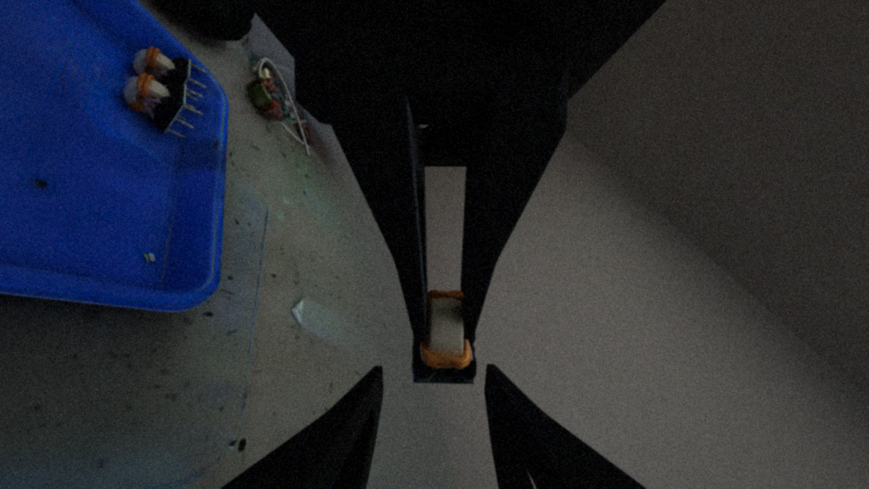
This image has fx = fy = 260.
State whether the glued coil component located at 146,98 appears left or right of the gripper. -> left
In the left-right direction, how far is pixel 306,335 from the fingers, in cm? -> 14.8cm to the left
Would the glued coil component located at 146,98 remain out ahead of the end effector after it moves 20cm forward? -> no
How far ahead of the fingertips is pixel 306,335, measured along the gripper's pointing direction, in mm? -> roughly 168mm
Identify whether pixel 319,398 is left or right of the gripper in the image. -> left
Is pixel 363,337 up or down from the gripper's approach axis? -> down
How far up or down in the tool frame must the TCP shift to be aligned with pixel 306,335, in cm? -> 10.4cm down
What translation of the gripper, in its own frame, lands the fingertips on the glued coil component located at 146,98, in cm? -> 22.0cm to the left; 13.1cm up; 13.4cm forward
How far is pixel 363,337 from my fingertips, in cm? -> roughly 35.5cm
